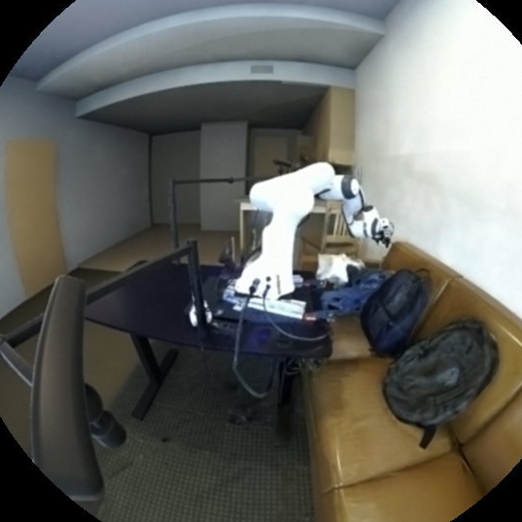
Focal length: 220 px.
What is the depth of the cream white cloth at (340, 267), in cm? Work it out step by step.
True size ≈ 20.6 cm
Edge pixels: (340, 253), (340, 286)
Size in pixels = 286 − 253 = 33 px
Depth = focal length × true size ÷ size in pixels = 220 × 20.6 ÷ 33 = 137.3 cm
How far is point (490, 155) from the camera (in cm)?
58.1
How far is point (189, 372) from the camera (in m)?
1.240
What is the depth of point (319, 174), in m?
0.764
